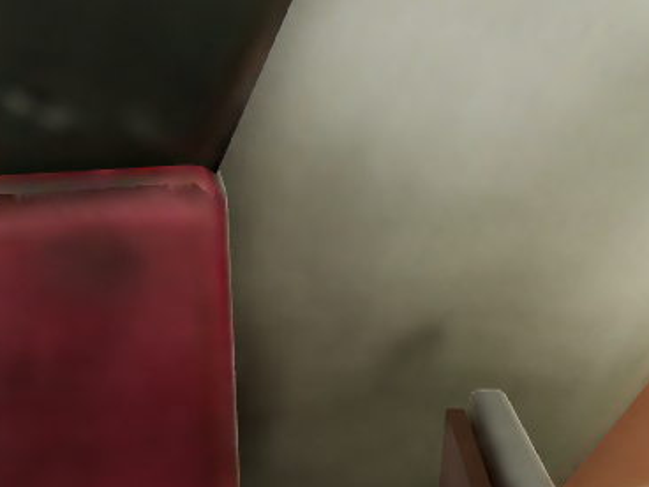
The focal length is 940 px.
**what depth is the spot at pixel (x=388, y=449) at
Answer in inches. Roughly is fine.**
Estimated at 6 in.

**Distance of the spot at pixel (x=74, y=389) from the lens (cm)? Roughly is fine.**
Maybe 10 cm.

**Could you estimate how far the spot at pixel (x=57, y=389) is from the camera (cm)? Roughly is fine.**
Approximately 10 cm.

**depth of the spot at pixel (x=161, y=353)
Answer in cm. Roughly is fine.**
I'd say 10 cm.

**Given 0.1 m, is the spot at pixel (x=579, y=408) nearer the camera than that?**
No

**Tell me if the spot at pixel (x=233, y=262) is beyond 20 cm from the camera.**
No

